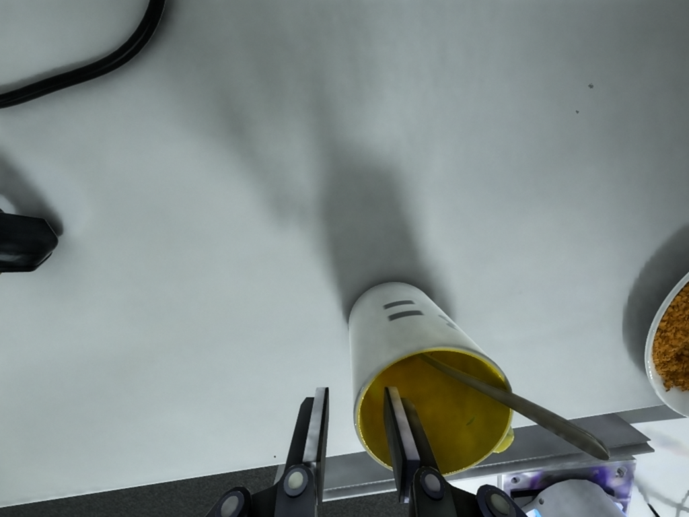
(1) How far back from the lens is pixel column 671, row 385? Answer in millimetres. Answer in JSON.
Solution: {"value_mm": 198}
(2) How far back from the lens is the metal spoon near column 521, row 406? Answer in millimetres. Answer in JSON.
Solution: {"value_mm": 98}
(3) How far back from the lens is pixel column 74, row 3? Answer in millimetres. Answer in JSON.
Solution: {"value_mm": 149}
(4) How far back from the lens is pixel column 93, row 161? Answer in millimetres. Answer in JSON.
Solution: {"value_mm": 171}
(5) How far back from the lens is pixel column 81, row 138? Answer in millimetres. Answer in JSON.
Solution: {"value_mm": 167}
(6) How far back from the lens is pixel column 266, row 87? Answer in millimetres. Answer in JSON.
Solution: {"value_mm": 161}
